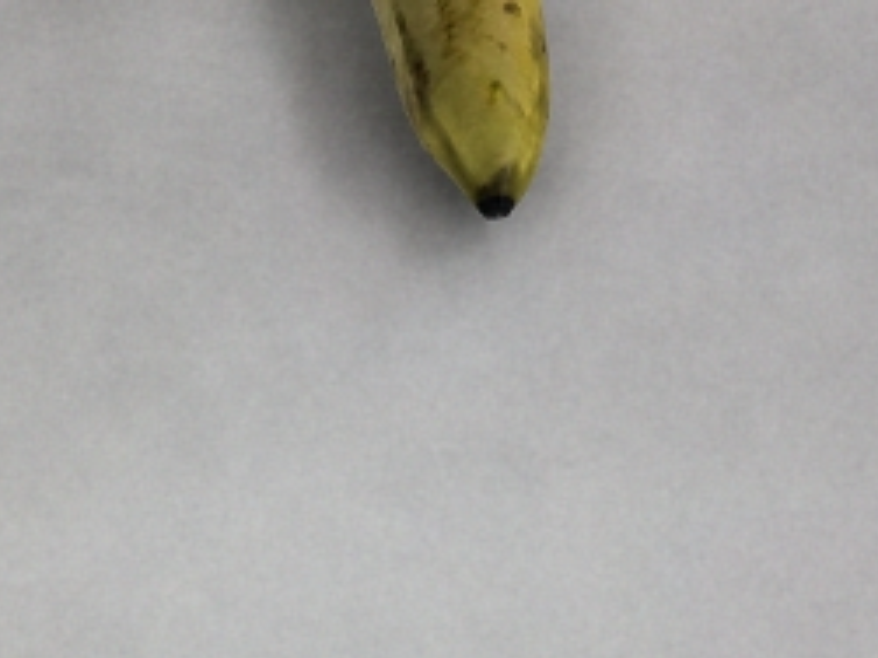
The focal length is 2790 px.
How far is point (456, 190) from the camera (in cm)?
63.7
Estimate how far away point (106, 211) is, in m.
0.636
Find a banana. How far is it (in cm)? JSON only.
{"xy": [498, 110], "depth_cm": 61.1}
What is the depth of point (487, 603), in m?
0.586
